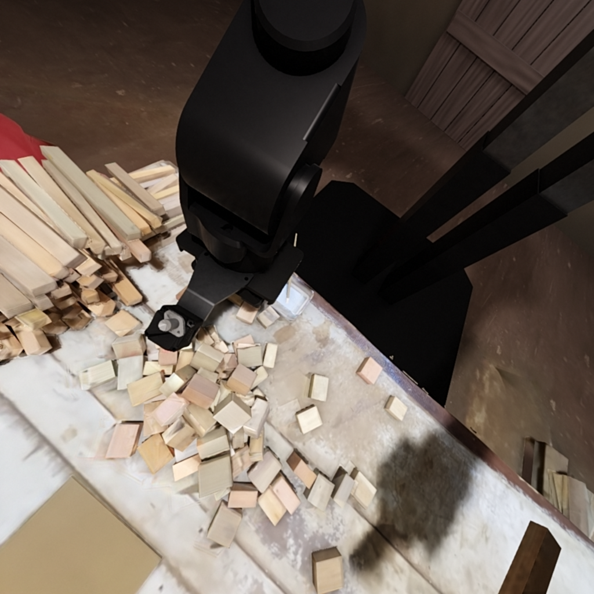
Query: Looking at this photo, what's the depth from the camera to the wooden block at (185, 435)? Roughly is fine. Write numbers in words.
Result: twenty-three centimetres
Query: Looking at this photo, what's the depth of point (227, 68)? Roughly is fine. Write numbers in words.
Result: ten centimetres
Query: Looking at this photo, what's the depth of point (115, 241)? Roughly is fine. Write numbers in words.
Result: twenty-four centimetres
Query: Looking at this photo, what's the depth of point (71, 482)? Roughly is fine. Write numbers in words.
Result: twenty-one centimetres
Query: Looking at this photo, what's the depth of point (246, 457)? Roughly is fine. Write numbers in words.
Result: twenty-five centimetres
